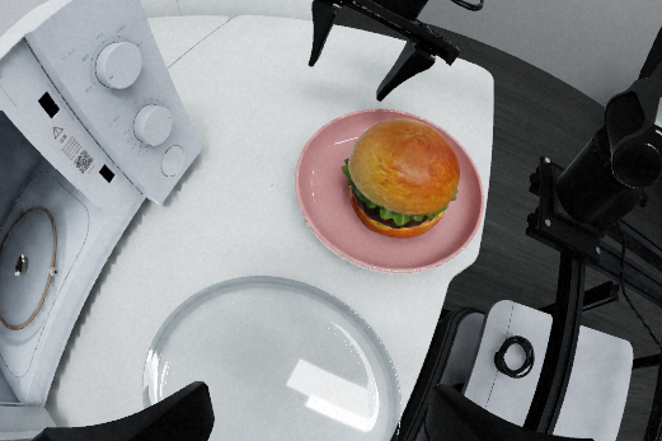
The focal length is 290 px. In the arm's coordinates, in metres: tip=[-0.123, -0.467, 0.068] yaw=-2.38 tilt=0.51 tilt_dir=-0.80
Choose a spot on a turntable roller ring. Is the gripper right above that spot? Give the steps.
Turntable roller ring: pixel (52, 268)
Where the gripper would land: (325, 377)
Gap right in the picture ≈ -0.315 m
Gap up in the picture ≈ 0.067 m
Picture right, in the arm's axes = (cos(yaw), sin(yaw)) = (cos(-2.38), sin(-2.38)) = (-0.724, -0.690)
Picture up, in the arm's axes = (-sin(yaw), cos(yaw)) = (0.690, -0.724)
Move = gap right × picture right + gap up × picture up = -0.315 × (-0.724, -0.690) + 0.067 × (0.690, -0.724) = (0.274, 0.169) m
New position = tip + move = (-0.123, -0.467) + (0.274, 0.169) = (0.151, -0.298) m
Distance to move = √(0.274² + 0.169²) = 0.322 m
Lined up (within 0.02 m)? 0.322 ≥ 0.02, so no
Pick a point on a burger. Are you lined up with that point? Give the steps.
Burger: pixel (391, 174)
Where the gripper would land: (325, 377)
Gap right in the picture ≈ 0.053 m
Gap up in the picture ≈ 0.151 m
Picture right, in the arm's axes = (cos(yaw), sin(yaw)) = (cos(-2.38), sin(-2.38)) = (-0.724, -0.690)
Picture up, in the arm's axes = (-sin(yaw), cos(yaw)) = (0.690, -0.724)
Move = gap right × picture right + gap up × picture up = 0.053 × (-0.724, -0.690) + 0.151 × (0.690, -0.724) = (0.066, -0.146) m
New position = tip + move = (-0.123, -0.467) + (0.066, -0.146) = (-0.057, -0.613) m
Distance to move = √(0.066² + (-0.146)²) = 0.160 m
Lined up (within 0.02 m)? 0.160 ≥ 0.02, so no
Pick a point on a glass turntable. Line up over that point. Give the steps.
Glass turntable: pixel (300, 352)
Where the gripper would land: (325, 377)
Gap right in the picture ≈ -0.022 m
Gap up in the picture ≈ 0.022 m
Picture right, in the arm's axes = (cos(yaw), sin(yaw)) = (cos(-2.38), sin(-2.38)) = (-0.724, -0.690)
Picture up, in the arm's axes = (-sin(yaw), cos(yaw)) = (0.690, -0.724)
Move = gap right × picture right + gap up × picture up = -0.022 × (-0.724, -0.690) + 0.022 × (0.690, -0.724) = (0.031, -0.001) m
New position = tip + move = (-0.123, -0.467) + (0.031, -0.001) = (-0.092, -0.468) m
Distance to move = √(0.031² + (-0.001)²) = 0.031 m
Lined up already (within 0.02 m)? 0.031 ≥ 0.02, so no
